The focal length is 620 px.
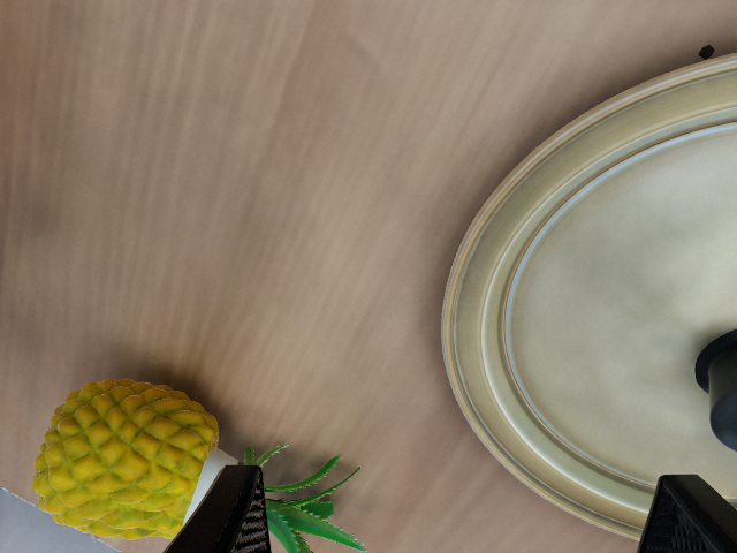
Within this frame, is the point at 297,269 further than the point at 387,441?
No

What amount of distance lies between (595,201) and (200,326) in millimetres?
151

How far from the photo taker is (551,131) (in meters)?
0.165

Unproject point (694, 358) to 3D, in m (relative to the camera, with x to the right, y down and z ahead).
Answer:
(0.091, 0.023, 0.174)

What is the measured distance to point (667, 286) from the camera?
0.546 feet

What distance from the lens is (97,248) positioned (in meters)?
0.234

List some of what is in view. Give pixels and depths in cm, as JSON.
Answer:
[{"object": "yellow pineapple", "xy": [122, 482], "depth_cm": 22.1}]

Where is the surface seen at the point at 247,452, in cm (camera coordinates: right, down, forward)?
(-5.3, 7.6, 27.2)

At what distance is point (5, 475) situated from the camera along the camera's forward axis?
346 mm

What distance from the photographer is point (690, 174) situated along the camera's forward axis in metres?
0.155

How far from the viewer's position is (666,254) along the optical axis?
0.536ft

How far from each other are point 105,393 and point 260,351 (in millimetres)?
61

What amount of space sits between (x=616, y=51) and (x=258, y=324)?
0.485ft

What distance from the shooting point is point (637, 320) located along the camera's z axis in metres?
0.174

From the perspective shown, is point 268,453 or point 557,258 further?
point 268,453

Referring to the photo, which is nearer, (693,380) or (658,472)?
(693,380)

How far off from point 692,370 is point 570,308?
0.123ft

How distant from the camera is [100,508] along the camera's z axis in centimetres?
22.1
